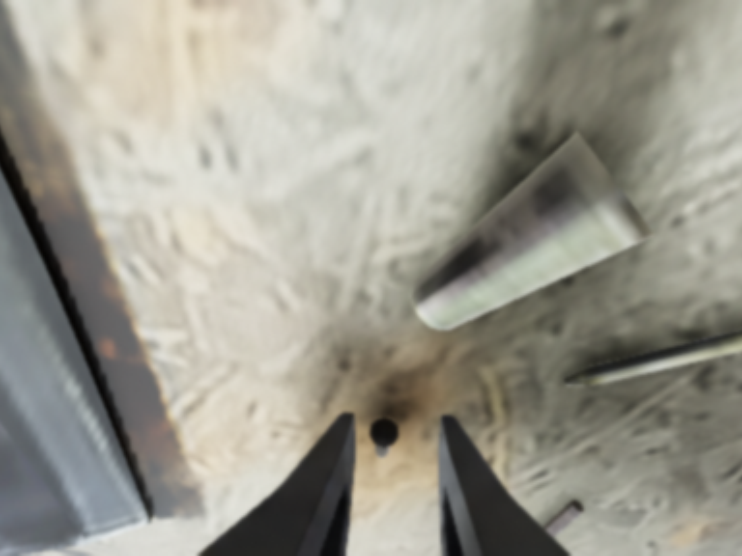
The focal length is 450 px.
The gripper needs to line up with the surface at column 570, row 412; what side-to-side move does that take? Report lengths in cm. Roughly is fine. Reply in plain English.
=> Roughly 4 centimeters to the right.
What do the fingertips have to move, sideways, up/down and forward/back, to reach the surface at column 636, row 410? Report lengths in cm. Roughly is fine. Reply in plain English.
=> To get to the surface at column 636, row 410: 6 centimeters to the right, 0 centimeters up and 1 centimeter forward.
Looking down the gripper's axis, how far ahead of the tips is the surface at column 737, row 458? Report lengths in cm. Roughly is fine. Reply in plain English.
=> The surface at column 737, row 458 is 1 centimeter ahead.
Work out how much the end effector should move sideways and vertically to point at the surface at column 737, row 458. Report lengths in cm. Roughly is fine. Reply in plain English.
=> You'd go 9 centimeters to the right and 1 centimeter down.
